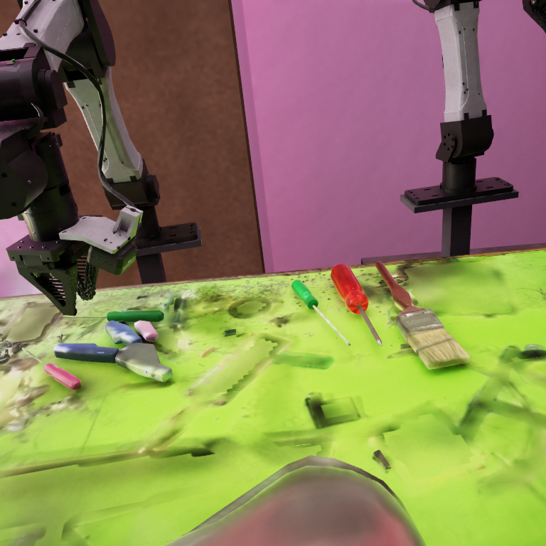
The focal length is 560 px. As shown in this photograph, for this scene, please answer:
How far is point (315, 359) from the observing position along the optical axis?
2.192ft

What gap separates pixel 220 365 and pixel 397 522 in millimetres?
367

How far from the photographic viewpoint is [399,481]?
0.491 m

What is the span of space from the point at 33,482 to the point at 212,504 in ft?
0.600

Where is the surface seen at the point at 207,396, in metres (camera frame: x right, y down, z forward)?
(-0.074, 0.139, 0.627)

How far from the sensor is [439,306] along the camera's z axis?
29.32 inches

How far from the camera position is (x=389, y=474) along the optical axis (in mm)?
500

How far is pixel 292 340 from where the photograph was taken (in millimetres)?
710

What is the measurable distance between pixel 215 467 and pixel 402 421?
18.9 cm

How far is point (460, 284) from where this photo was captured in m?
0.792

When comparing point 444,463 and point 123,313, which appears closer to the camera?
point 444,463

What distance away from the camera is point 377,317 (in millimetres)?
737

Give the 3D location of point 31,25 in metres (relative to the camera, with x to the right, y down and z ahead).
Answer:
(-0.267, -0.274, 0.618)

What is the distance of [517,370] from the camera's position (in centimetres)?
61.1

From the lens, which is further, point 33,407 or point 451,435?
point 33,407

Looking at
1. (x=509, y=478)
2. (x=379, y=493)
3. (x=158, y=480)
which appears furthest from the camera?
(x=158, y=480)

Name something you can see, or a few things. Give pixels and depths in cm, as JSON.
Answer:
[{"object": "paint brush", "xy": [424, 321], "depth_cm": 69.2}, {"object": "red handled screwdriver", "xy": [345, 285], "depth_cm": 76.4}]

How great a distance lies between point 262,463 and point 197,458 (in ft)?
0.215
